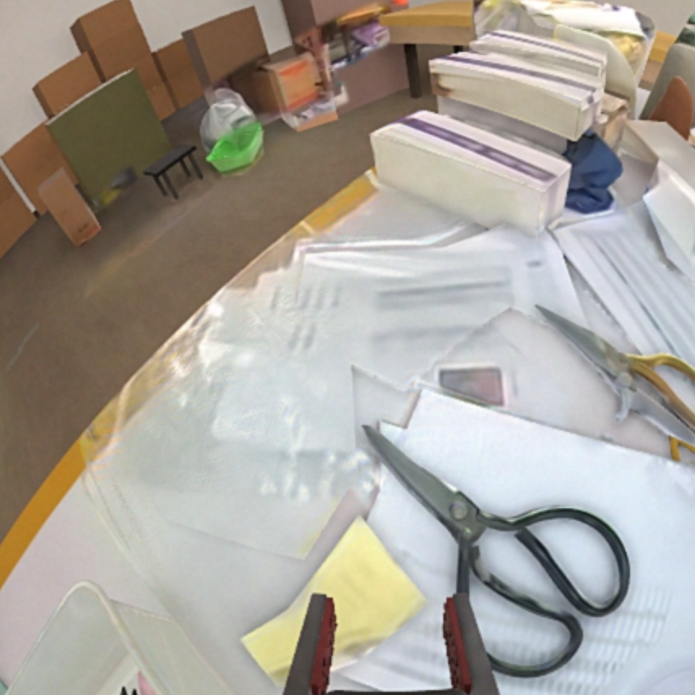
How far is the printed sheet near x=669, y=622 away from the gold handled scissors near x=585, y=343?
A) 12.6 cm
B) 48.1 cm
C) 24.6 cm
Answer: C)
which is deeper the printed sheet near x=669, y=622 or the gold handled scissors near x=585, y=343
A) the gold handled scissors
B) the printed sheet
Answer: A)
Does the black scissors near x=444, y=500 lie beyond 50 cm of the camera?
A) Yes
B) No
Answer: B)
